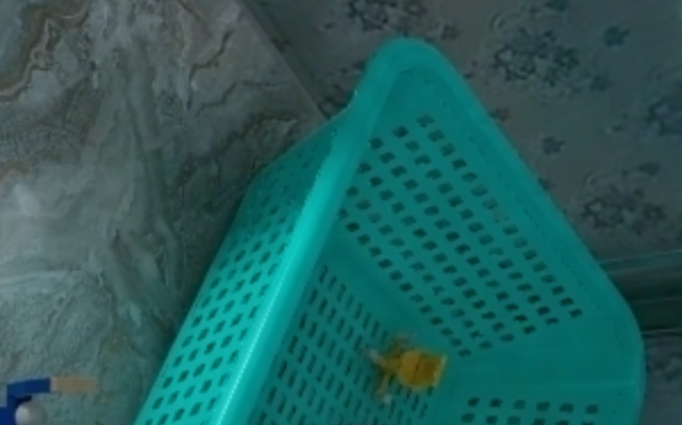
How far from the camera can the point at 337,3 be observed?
2.204 feet

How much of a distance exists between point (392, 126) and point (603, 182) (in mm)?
172

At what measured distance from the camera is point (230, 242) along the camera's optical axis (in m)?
0.56

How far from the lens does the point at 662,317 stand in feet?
2.34

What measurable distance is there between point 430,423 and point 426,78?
225 mm

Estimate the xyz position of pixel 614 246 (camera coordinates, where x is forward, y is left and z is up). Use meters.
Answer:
(0.722, -0.166, -0.021)

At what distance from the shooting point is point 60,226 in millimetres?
501

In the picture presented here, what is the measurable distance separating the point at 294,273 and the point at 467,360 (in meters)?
0.27

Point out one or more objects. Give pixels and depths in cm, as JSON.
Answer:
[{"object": "small yellow toy", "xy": [414, 362], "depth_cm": 62.1}]

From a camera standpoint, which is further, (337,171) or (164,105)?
(164,105)

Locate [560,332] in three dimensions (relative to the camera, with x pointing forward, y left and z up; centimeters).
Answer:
(66.7, -12.4, -6.9)

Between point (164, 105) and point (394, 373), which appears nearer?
point (164, 105)

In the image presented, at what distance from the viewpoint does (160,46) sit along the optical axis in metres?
0.57

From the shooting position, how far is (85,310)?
50.4 centimetres

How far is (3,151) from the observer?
485 mm

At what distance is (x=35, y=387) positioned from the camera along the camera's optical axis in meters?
0.40

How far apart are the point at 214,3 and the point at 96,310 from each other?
18.3 cm
